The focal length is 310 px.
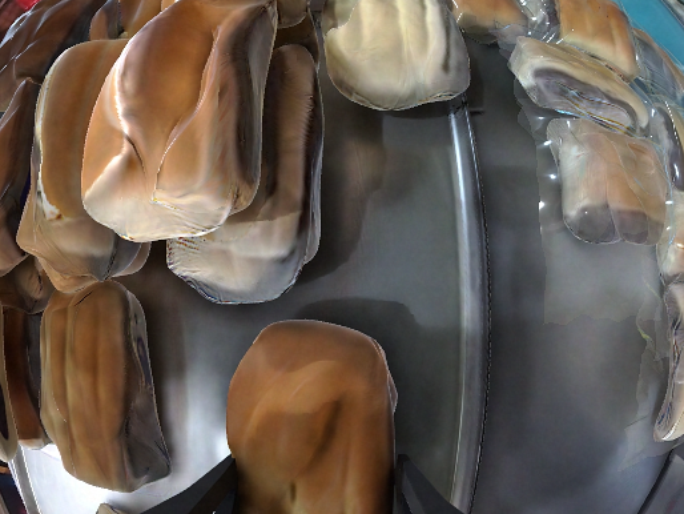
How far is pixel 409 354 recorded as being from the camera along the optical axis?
13.3 centimetres

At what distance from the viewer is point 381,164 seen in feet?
0.503

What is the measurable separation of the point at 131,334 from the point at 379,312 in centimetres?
11.7

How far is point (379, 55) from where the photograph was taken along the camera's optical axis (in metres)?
0.116

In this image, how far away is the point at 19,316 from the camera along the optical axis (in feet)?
0.363

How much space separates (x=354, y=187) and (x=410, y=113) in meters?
0.058

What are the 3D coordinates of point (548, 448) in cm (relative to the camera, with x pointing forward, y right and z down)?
(12.1, 11.6, 10.4)

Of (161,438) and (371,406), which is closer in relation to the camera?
(371,406)

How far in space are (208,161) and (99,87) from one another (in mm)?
86

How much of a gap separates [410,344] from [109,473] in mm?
161

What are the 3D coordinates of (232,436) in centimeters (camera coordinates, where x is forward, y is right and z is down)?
(9.2, -3.9, 6.3)

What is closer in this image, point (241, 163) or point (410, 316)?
point (241, 163)

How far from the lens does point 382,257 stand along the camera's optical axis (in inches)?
5.63

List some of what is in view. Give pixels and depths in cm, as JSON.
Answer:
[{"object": "pale filled bun", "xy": [390, 68], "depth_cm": 12.1}, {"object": "bagged bun", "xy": [588, 92], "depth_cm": 11.6}]

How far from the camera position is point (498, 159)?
156 mm

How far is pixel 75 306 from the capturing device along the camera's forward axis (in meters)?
0.109

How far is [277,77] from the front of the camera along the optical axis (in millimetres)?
117
